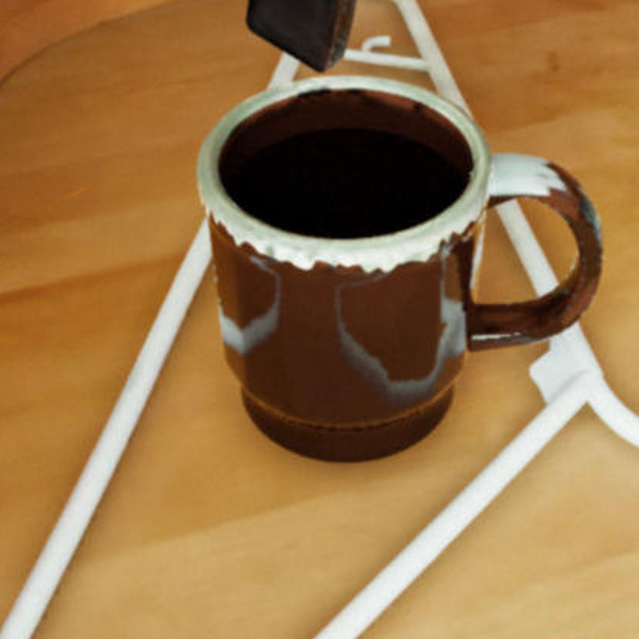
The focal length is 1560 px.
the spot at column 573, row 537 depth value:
0.41 m.
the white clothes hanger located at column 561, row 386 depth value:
0.45 m.
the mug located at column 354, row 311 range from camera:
0.39 m.
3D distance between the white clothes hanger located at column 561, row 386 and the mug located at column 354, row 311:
0.09 m.
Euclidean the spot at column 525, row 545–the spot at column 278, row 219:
0.12 m.
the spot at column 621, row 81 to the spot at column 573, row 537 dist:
0.22 m.
